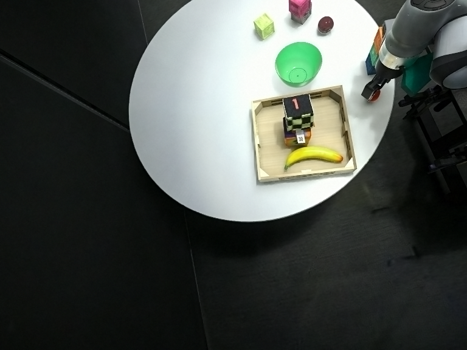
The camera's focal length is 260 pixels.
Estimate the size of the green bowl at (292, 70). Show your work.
Actual span ≈ 15.5 cm
Edges: (281, 80), (315, 46)
Span in pixels = √((315 − 281)² + (80 − 46)²) = 48 px
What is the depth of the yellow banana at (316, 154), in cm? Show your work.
Actual span ≈ 15.6 cm
Edges: (286, 159), (336, 152)
Span in pixels = √((336 − 286)² + (159 − 152)²) = 50 px
Depth = focal length × actual span ÷ span in pixels = 260 × 15.6 ÷ 50 = 81.1 cm
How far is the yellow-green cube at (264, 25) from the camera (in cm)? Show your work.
Actual span ≈ 7.5 cm
Edges: (258, 17), (270, 34)
Span in pixels = √((270 − 258)² + (34 − 17)²) = 21 px
Depth = focal length × actual span ÷ span in pixels = 260 × 7.5 ÷ 21 = 92.9 cm
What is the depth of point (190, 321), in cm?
139.5
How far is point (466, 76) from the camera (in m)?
0.49
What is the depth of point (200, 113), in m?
0.99
